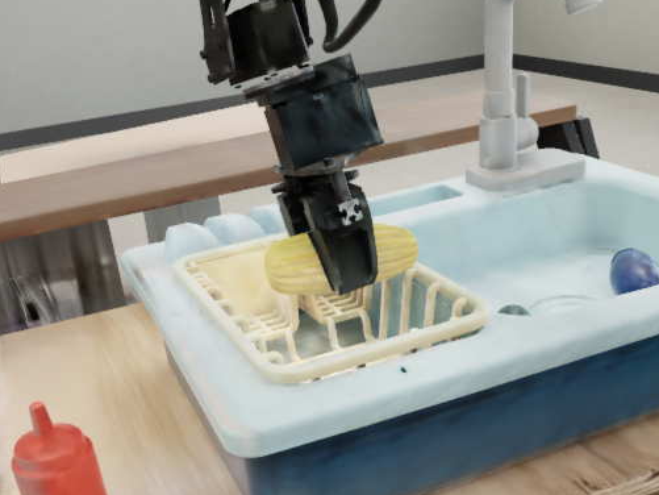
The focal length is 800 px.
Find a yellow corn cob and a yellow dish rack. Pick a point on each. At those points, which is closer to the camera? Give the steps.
Yellow corn cob: at (290, 266), depth: about 41.6 cm
Yellow dish rack: at (213, 271), depth: about 51.1 cm
Compare the depths: 41.6 < 51.1
Answer: yellow corn cob
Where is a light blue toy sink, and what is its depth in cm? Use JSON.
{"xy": [475, 229], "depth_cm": 59.6}
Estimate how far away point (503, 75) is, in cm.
59.1
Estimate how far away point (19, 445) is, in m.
0.338
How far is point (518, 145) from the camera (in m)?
0.619
